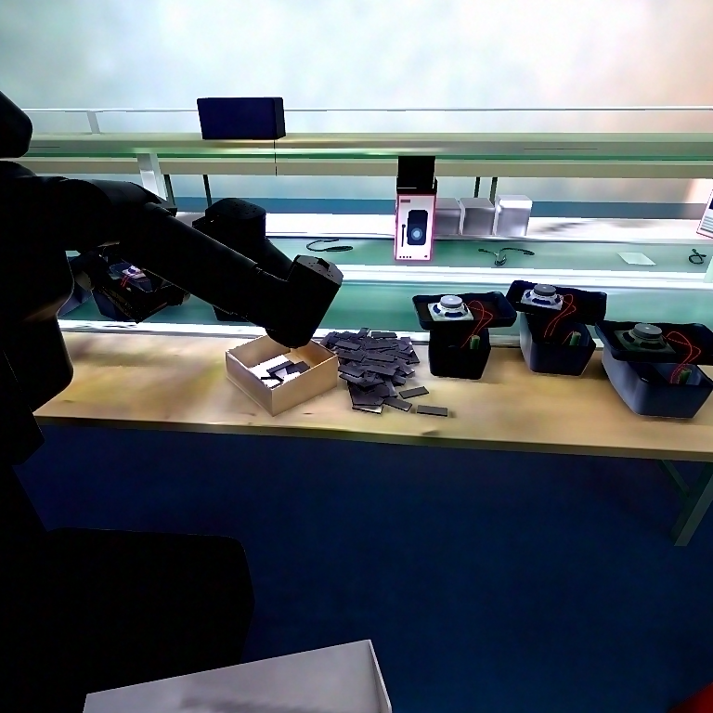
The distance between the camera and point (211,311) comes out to 1.42 m.
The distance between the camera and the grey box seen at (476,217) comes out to 2.05 m.
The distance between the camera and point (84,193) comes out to 0.56 m.
